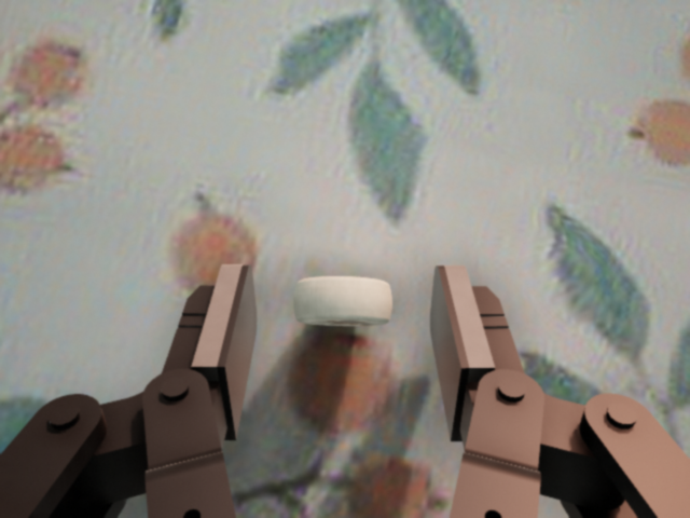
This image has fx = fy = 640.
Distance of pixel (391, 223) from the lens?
6.8 inches
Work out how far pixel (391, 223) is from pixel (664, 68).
3.5 inches
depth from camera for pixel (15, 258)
6.8 inches
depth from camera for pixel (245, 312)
5.8 inches
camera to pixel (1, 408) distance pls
6.5 inches
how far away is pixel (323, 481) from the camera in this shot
6.4 inches
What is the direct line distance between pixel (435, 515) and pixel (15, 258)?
5.1 inches
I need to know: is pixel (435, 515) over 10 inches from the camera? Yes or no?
no
